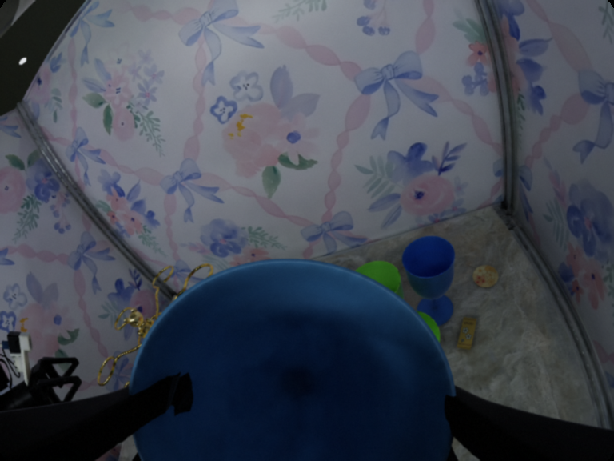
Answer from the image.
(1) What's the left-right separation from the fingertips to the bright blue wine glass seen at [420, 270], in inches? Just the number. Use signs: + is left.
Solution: -8.1
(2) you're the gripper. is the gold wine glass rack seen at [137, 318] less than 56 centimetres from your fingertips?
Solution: yes
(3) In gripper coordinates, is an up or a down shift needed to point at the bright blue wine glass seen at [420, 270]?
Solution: down
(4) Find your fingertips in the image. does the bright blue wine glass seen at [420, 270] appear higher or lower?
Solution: higher
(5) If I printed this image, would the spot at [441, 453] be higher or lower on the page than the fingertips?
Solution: lower
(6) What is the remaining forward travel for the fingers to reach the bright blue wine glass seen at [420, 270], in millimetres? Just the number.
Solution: 342
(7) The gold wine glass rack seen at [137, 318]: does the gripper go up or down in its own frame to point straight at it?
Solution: down
